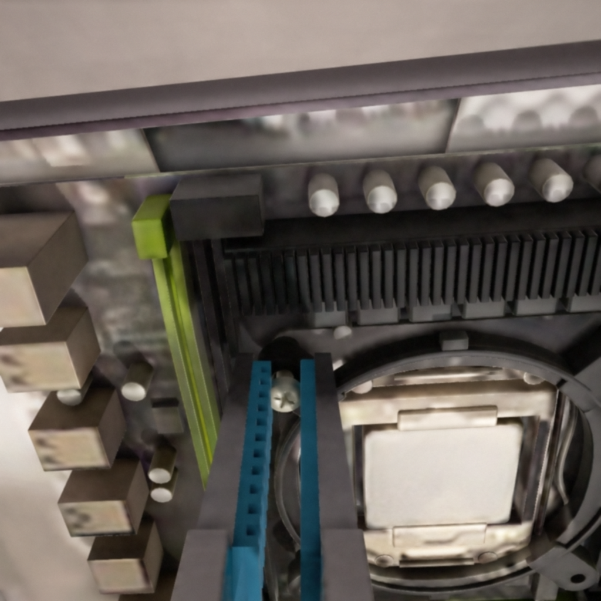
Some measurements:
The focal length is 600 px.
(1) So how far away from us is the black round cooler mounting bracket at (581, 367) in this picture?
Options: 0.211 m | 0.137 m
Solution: 0.137 m
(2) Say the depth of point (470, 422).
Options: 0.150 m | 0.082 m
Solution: 0.150 m
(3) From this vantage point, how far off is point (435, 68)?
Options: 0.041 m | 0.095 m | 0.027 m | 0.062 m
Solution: 0.095 m
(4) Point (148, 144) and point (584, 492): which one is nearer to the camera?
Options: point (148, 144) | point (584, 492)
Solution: point (148, 144)
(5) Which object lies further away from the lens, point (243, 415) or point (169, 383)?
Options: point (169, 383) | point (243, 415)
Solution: point (169, 383)
